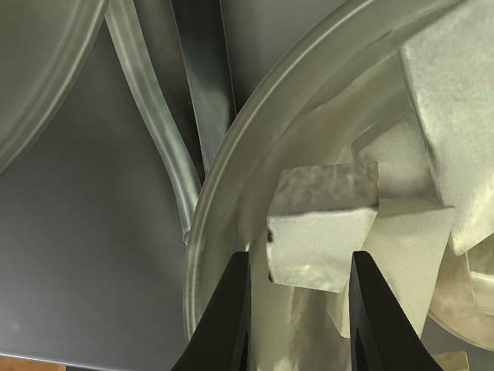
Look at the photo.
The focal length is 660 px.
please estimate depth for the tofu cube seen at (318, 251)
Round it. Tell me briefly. Estimated at 17 cm.
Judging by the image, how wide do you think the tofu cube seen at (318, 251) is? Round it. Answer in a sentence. It measures about 3 cm.
